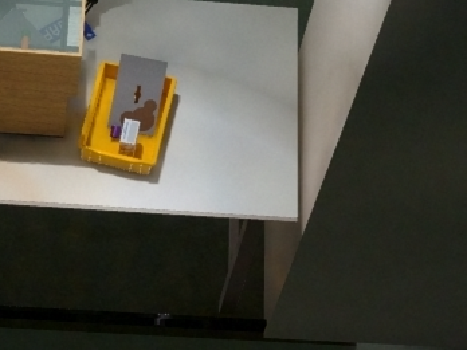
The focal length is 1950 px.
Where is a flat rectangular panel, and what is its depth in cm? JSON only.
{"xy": [129, 81], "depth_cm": 453.7}
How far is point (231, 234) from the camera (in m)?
5.097
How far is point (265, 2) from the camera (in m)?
5.632
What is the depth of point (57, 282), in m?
5.133
